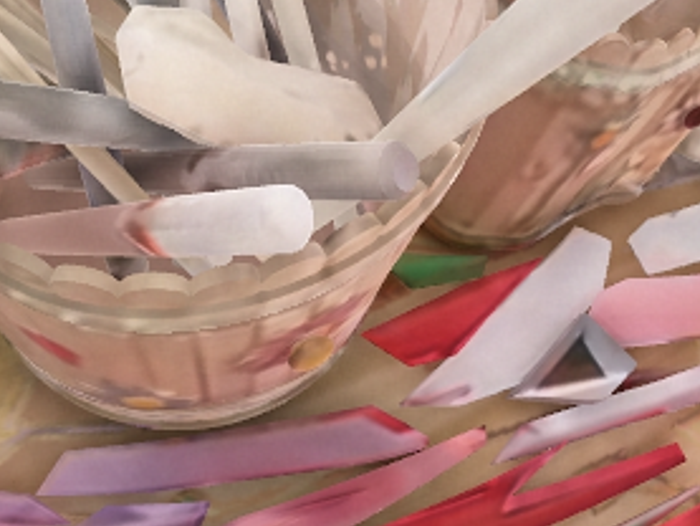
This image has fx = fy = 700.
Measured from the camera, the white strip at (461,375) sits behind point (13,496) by 4 cm.
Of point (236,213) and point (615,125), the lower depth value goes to point (236,213).
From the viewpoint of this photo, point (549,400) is 19 cm away.
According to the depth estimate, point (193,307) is 9 cm from the camera.
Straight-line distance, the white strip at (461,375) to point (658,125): 9 cm.
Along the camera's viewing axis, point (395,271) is 20 cm out.
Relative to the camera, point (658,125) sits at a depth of 18 cm.
